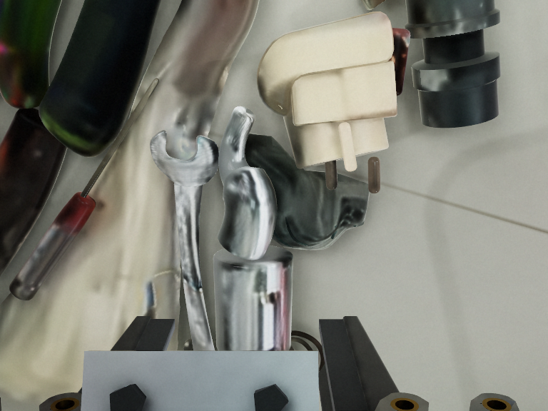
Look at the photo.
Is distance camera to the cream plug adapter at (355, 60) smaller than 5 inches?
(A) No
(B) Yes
(A) No
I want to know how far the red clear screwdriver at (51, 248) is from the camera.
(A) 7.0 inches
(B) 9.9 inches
(B) 9.9 inches
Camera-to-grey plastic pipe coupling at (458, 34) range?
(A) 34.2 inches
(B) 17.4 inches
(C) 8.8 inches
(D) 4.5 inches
(C) 8.8 inches
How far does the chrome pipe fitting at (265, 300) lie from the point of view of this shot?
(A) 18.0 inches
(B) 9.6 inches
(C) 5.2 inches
(B) 9.6 inches
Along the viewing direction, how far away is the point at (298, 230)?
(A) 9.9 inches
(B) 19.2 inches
(A) 9.9 inches
